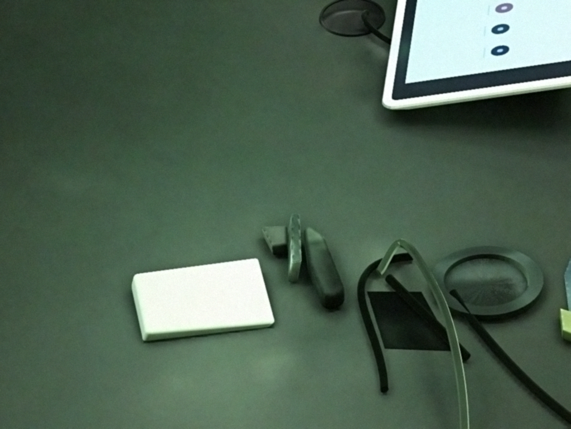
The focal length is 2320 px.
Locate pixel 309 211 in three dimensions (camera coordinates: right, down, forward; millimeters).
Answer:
(19, -2, 1822)

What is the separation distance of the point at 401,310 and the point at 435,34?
1.067ft

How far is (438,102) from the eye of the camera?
1.889m

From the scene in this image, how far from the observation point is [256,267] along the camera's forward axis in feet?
5.753

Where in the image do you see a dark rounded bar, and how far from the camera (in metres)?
(332,292), 1.722 metres

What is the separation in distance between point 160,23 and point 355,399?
50.9cm

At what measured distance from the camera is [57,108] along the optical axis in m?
1.941

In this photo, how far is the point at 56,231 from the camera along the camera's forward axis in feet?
5.950

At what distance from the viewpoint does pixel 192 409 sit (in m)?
1.652

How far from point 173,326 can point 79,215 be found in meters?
0.164

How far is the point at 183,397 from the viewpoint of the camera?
1.662m

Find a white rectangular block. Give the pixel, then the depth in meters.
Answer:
[216, 285], 1.739 meters

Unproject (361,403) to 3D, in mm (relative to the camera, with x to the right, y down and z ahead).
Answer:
(54, 134, 1651)

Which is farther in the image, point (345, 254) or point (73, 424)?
point (345, 254)

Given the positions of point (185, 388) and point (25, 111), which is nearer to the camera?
point (185, 388)

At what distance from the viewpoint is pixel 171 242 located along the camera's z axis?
179.9 cm

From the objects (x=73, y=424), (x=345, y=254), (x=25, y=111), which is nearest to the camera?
(x=73, y=424)

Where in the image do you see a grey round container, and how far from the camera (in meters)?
(512, 278), 1.750 meters

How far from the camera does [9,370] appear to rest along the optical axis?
5.547ft

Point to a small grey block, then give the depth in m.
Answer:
(274, 238), 1.780 m

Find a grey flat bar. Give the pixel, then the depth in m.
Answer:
(296, 260), 1.744 m

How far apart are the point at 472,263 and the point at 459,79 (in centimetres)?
20.3
